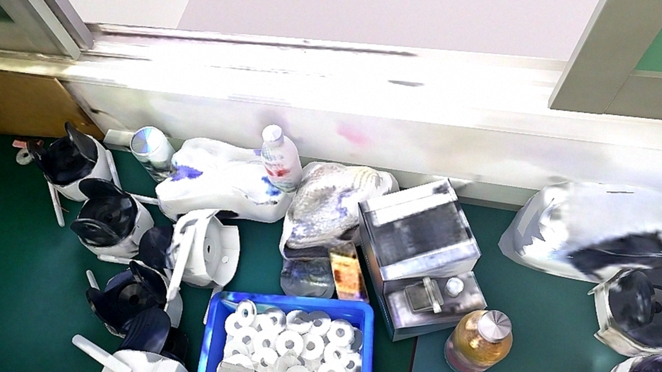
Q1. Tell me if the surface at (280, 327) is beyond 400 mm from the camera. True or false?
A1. True.

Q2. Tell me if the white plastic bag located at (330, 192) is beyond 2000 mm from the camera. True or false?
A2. False.

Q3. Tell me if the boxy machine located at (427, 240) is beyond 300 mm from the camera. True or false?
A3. True.

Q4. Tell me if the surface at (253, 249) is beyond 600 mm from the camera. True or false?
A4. True.

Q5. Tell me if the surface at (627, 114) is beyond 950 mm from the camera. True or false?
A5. False.

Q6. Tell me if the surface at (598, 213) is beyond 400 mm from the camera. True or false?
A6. True.

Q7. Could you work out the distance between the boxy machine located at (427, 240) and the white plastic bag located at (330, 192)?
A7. Around 197 mm.

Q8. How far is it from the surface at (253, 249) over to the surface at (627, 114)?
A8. Around 592 mm.

